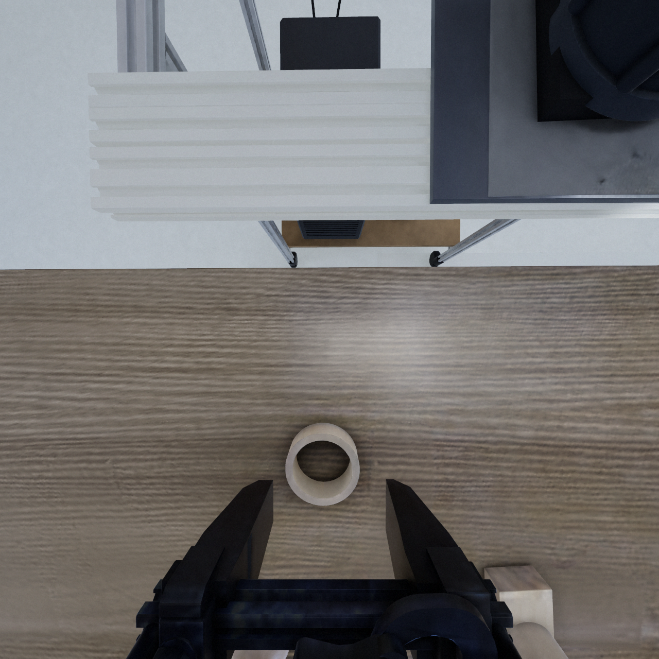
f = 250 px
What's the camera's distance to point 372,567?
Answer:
155 millimetres
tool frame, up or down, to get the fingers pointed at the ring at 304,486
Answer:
down
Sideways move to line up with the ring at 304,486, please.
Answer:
left: 14 millimetres
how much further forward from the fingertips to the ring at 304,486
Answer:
29 millimetres
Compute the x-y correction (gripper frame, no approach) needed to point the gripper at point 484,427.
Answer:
right: 96 millimetres / up: 19 millimetres
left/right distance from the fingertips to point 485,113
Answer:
right: 87 millimetres
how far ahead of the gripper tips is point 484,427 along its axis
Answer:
38 millimetres
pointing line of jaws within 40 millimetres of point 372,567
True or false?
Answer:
false
